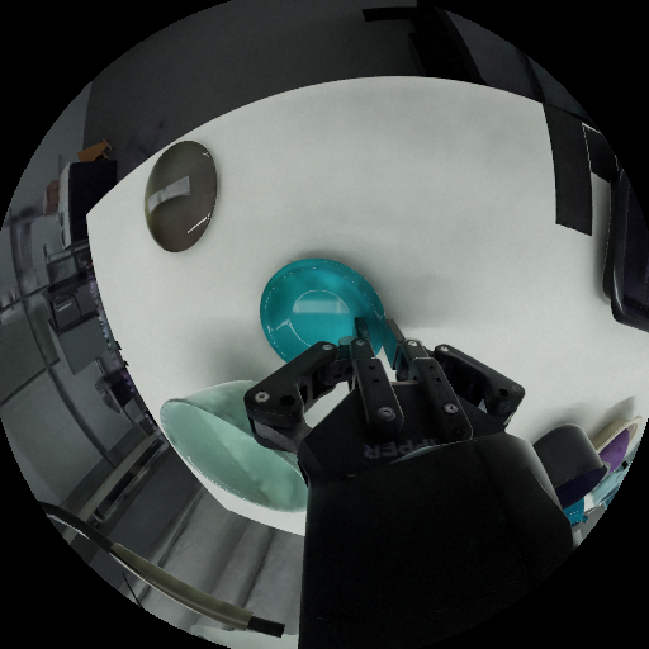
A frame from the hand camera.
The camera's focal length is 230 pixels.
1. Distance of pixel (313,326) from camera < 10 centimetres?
no
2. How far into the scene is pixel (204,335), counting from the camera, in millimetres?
about 231 millimetres
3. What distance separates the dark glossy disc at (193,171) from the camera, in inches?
about 5.8 inches
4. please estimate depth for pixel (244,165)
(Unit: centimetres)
about 14.8 centimetres
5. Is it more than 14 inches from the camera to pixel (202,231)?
no
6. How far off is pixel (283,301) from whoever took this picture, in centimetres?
about 18.0 centimetres
